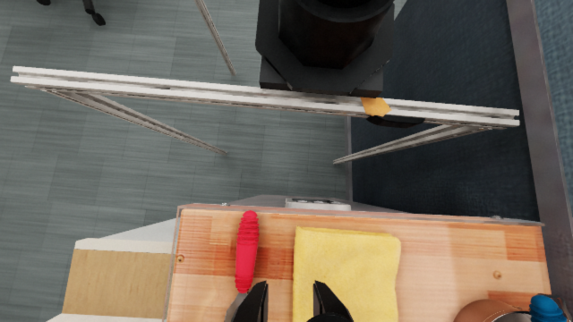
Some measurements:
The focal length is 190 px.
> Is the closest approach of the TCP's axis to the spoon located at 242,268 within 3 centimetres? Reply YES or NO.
NO
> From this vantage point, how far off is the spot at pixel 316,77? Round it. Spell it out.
twenty-one centimetres
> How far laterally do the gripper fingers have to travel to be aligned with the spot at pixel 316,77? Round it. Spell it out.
three centimetres right
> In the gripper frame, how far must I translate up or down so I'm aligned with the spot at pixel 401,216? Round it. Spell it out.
five centimetres up
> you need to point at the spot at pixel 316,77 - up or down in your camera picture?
up
